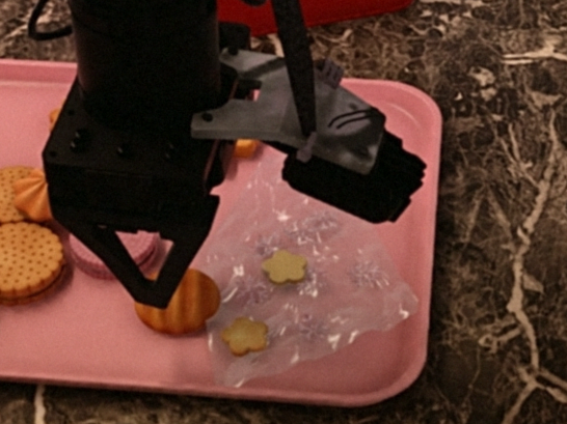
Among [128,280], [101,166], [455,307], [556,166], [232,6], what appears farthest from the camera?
[232,6]

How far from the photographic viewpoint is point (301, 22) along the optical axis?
60.1cm

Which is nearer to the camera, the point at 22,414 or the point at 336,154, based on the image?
the point at 336,154

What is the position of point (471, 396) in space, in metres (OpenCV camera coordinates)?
(0.083, 0.081, 0.706)

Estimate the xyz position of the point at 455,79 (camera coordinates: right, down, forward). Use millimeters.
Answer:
(93, -72, 867)

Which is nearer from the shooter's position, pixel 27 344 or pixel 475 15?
pixel 27 344

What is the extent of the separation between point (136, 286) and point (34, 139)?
0.166 metres

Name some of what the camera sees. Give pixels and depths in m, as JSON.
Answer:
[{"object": "small flower shaped cookie", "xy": [243, 328], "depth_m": 0.727}, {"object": "round cookie", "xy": [1, 255], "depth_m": 0.755}]

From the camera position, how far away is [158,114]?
631mm

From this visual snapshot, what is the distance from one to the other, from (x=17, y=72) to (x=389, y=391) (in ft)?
0.978

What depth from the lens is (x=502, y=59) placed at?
87.9cm

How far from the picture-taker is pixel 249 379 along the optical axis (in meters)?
0.711

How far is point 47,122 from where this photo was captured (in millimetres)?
843

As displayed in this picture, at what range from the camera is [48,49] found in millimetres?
894

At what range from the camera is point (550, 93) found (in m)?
0.857

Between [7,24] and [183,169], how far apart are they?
325 millimetres

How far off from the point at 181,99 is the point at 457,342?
186 mm

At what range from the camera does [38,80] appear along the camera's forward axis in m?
0.865
